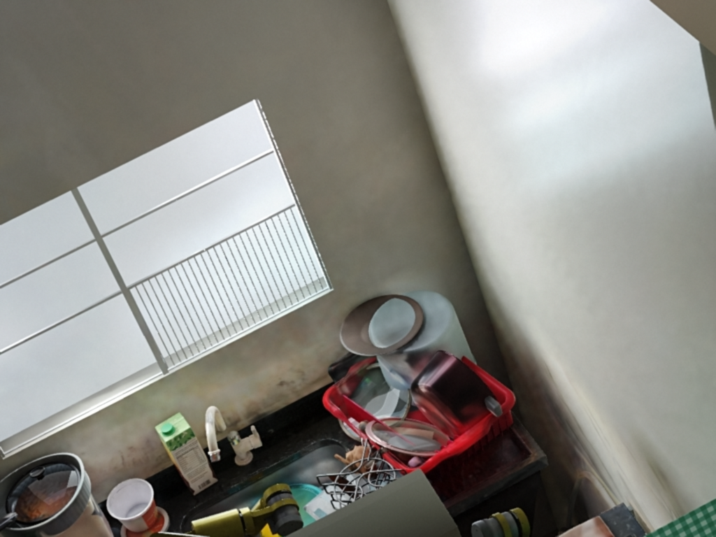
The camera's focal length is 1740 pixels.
Give me the width of the plastic container at (129, 507), please. Answer in metres. Reply in plain English. Answer: roughly 0.13m
check: width of the juice carton at (184, 443) < 0.2m? (yes/no) Answer: Yes
Width across the maroon pot at (460, 407), please. Answer in metres. Reply in plain English. Answer: I'd estimate 0.19m.
Distance of the metal wire rack at (401, 470) from the lens? Answer in metres. Reply in plain English. Answer: Roughly 4.08m from the viewpoint.
